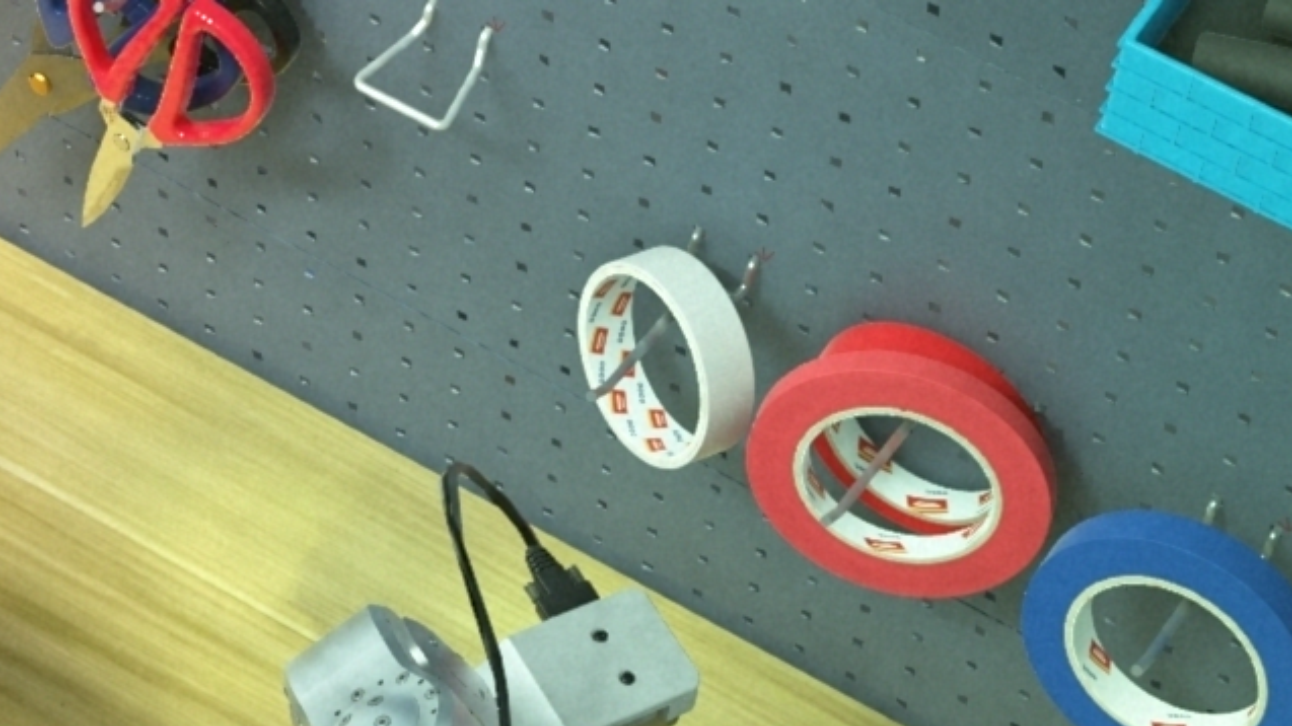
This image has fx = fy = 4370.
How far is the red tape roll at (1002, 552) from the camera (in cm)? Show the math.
Real span ~ 11.4 cm
Edges: (752, 423), (1050, 523)
Apparent span = sqrt((1050 - 752)**2 + (523 - 423)**2) = 314 px
Depth = focal length * real span / apparent span = 4370 * 11.4 / 314 = 158.7 cm
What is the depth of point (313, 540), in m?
1.809
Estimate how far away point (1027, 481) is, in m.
1.579
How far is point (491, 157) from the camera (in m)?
1.661
